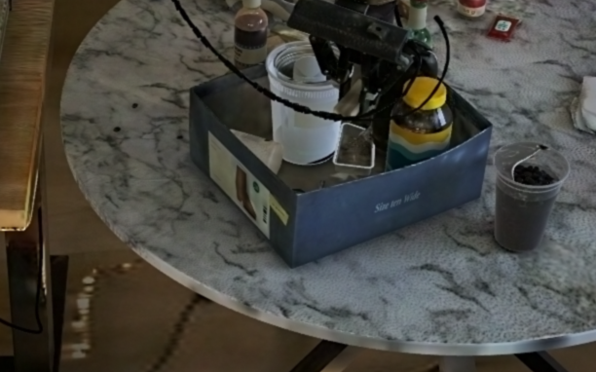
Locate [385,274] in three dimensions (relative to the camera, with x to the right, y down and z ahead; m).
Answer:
(0.109, 0.110, 1.848)

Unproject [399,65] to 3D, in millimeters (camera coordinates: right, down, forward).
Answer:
(124, -146, 1799)

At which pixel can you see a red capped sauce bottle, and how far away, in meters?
(247, 30), 2.122 meters

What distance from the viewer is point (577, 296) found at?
183.0 centimetres

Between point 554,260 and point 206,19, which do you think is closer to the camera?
point 554,260

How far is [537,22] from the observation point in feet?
7.693

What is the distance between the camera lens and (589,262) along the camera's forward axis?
1.883 metres

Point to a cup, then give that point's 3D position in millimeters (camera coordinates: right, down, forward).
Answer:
[531, 223], at (292, 47, 1855)

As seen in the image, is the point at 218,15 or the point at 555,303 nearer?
the point at 555,303

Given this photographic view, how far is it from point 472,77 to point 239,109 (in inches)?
15.52

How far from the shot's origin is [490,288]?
1834 millimetres

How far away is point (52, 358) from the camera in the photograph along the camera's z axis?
253.4cm

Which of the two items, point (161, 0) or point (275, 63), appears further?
point (161, 0)

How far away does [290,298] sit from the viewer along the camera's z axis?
1.804 m

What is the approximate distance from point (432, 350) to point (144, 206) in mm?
435

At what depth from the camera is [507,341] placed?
1.761 m

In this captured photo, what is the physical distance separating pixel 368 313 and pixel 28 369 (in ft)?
2.928

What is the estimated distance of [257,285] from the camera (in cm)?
182.0

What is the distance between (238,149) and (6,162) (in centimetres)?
37.2
